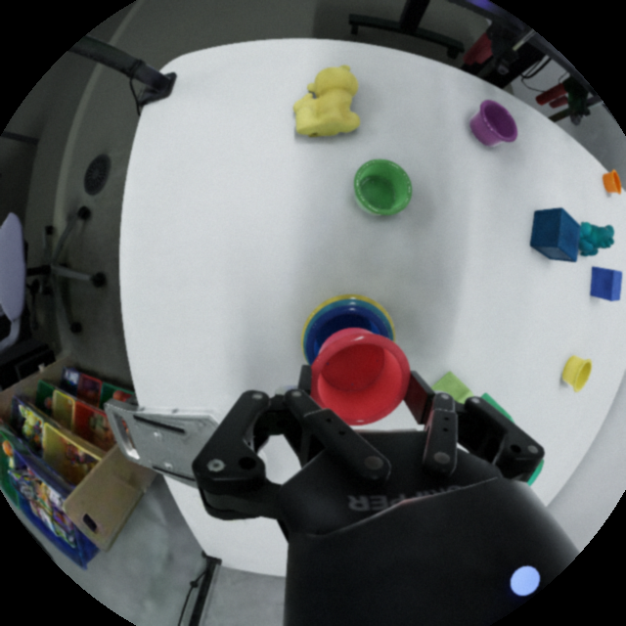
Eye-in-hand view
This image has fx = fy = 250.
Q: What's the remaining forward stroke to the teal toy located at (585, 248), in cm?
A: Approx. 7.1cm
Q: Align with the green cup located at (392, 204): left or right?
A: Right
Q: The yellow toy located at (315, 118) sits on which side of the fingers, left or right?
A: Left
Q: In order to align with the large yellow cup located at (367, 300), should the arm translate left or right?
A: Right
Q: Let me know the depth of the large yellow cup located at (367, 300). In cm, please.
A: Approx. 21.1cm
Q: Which way, and how far, should the hand shift sideways to be centered on the teal toy located at (585, 248), in cm?
A: Right: 39.7cm
Q: Robot, how far forward along the approach axis is the yellow toy located at (315, 118) from your fingertips, in cm?
A: Approx. 6.9cm
